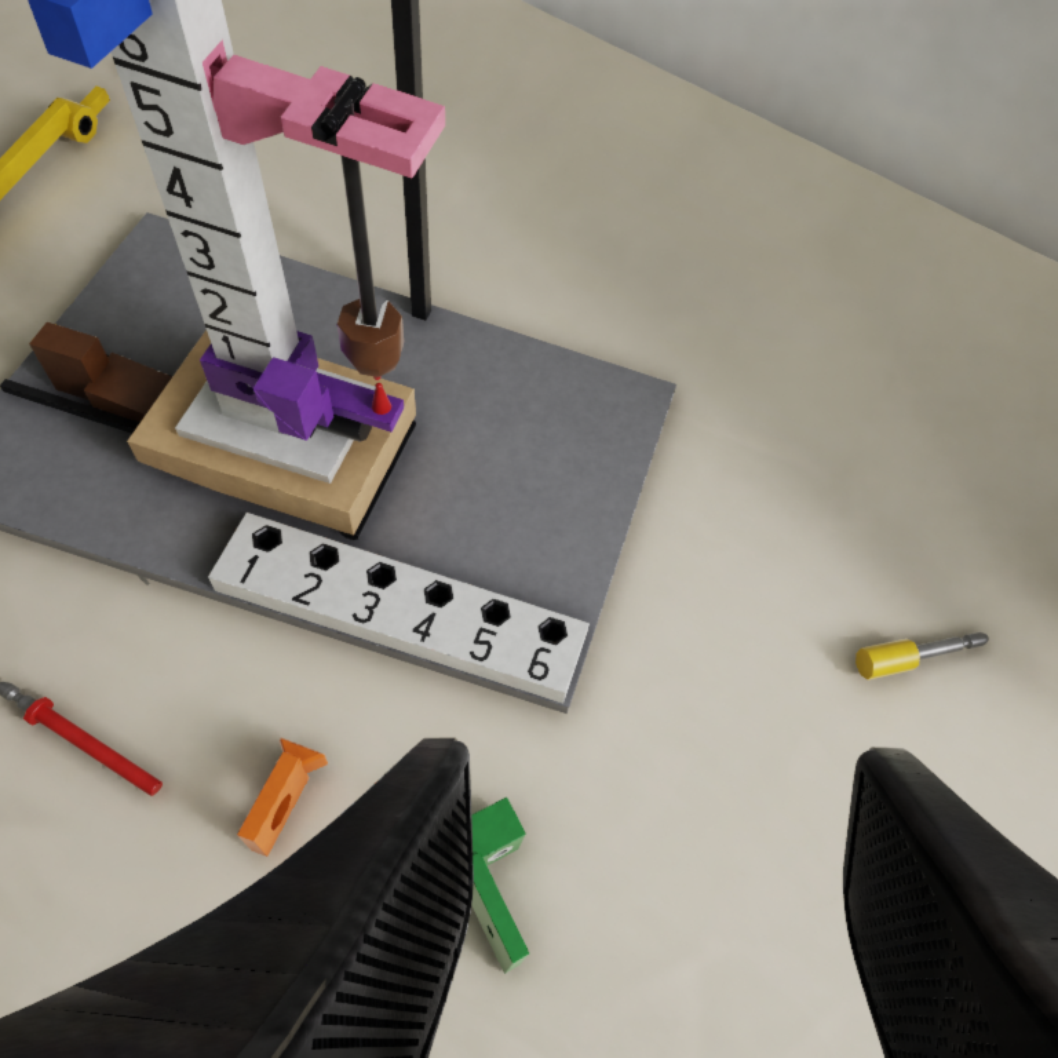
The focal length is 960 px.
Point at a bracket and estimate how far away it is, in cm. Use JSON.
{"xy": [401, 149], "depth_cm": 27.3}
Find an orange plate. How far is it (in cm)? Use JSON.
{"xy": [272, 810], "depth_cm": 35.8}
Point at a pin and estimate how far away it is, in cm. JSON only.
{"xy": [887, 659], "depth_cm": 44.5}
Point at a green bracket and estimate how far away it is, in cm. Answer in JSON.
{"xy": [495, 839], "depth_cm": 36.9}
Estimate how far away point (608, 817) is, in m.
0.40
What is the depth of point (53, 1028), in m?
0.06
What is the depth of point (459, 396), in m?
0.48
